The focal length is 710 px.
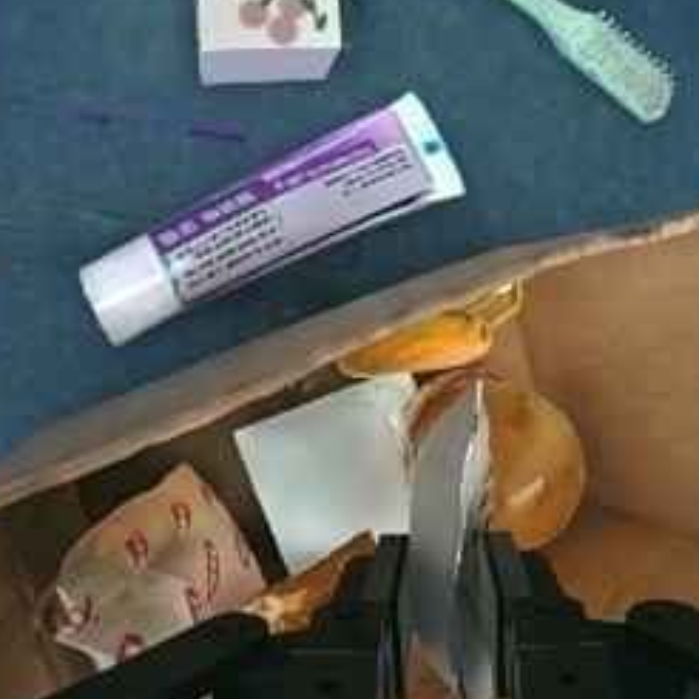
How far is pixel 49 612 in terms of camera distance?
0.18 m

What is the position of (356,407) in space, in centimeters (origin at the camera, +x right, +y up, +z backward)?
(0.3, -2.3, -27.6)

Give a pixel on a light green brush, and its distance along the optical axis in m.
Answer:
[598,58], 0.338 m

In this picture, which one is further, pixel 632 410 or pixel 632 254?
pixel 632 410

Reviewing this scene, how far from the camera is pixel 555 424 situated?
28.4 cm

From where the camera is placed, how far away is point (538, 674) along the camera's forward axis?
0.08m

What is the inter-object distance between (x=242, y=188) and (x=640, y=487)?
0.21 meters

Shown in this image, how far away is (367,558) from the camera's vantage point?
0.485 feet

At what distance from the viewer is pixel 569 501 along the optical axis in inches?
11.34

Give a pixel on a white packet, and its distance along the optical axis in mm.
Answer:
(458,475), 128 mm

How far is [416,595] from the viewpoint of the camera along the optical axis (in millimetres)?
142

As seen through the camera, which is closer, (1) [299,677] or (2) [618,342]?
(1) [299,677]

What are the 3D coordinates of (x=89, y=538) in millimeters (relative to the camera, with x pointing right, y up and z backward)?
(-80, -56, -201)

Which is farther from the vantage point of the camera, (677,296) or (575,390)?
(575,390)

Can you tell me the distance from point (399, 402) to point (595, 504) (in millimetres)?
107

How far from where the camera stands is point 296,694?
8.0 cm

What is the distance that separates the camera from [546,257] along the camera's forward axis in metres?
0.16

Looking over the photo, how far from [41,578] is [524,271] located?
172 mm

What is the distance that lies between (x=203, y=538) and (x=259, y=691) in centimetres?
14.6
